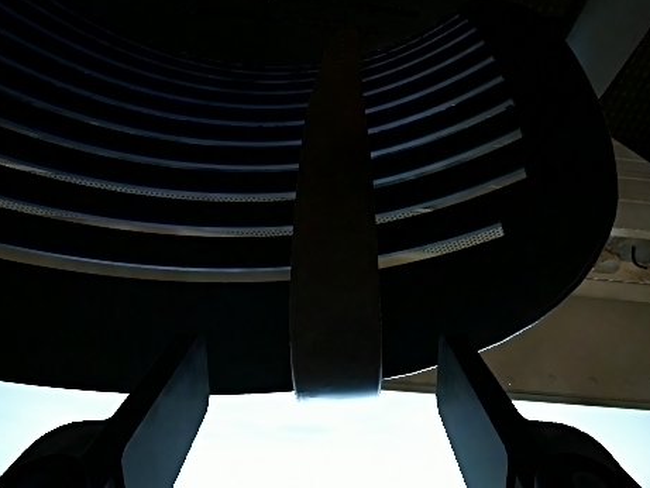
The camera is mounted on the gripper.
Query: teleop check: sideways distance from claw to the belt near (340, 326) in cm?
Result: Roughly 0.6 centimetres to the right.
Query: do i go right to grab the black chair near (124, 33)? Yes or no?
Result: No
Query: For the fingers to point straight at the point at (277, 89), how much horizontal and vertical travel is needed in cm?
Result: Needs 4.6 centimetres to the left and 9.7 centimetres up to point at the point at (277, 89).
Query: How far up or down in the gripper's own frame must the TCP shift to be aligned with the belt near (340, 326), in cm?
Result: The up/down move of the end effector in its own frame that lines it up with the belt near (340, 326) is 1.8 centimetres down.
